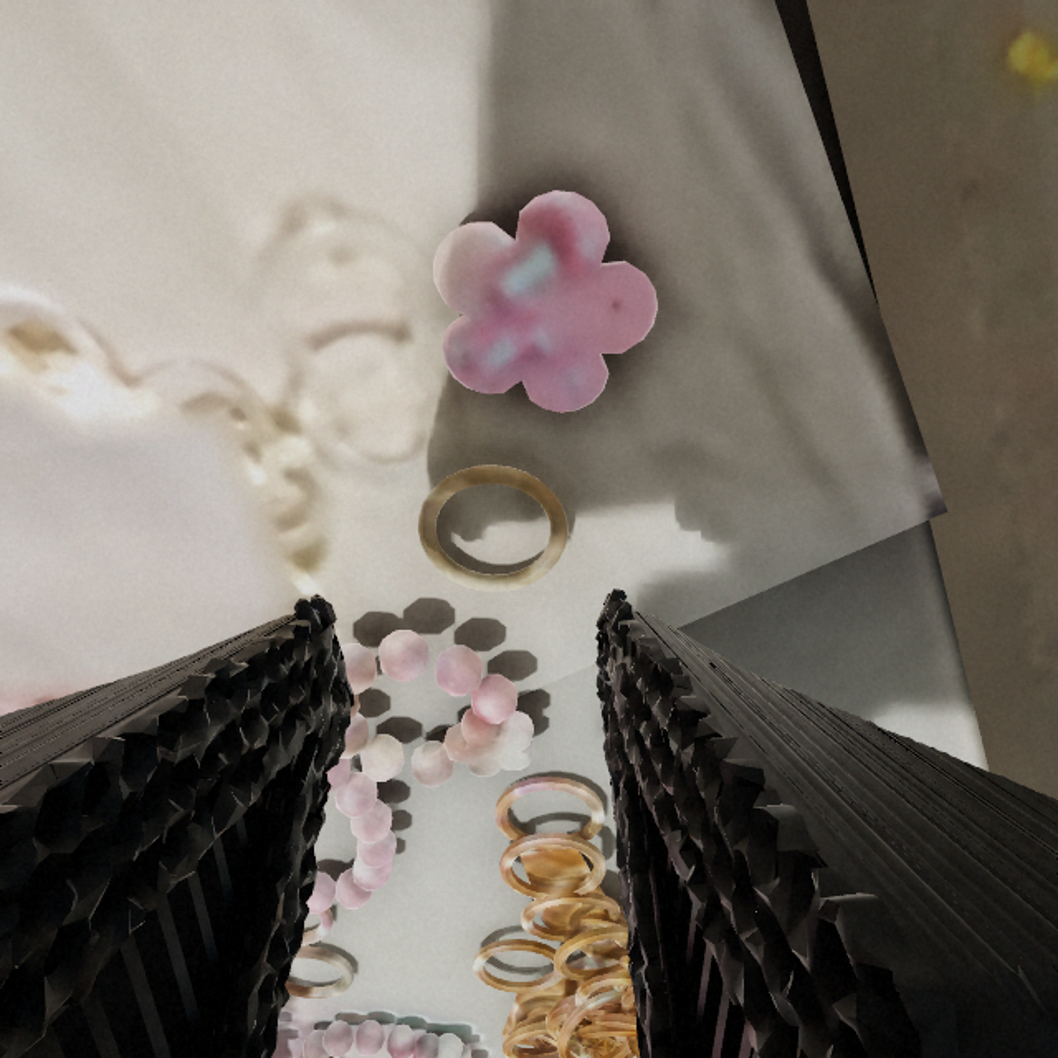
The true width of the gold ring seen at column 453, row 480 is 23 millimeters.
The breadth of the large pink flower bead seen at column 518, row 288 is about 27 millimeters.
Between the gold ring seen at column 453, row 480 and the large pink flower bead seen at column 518, row 288, the distance is 31 millimeters.
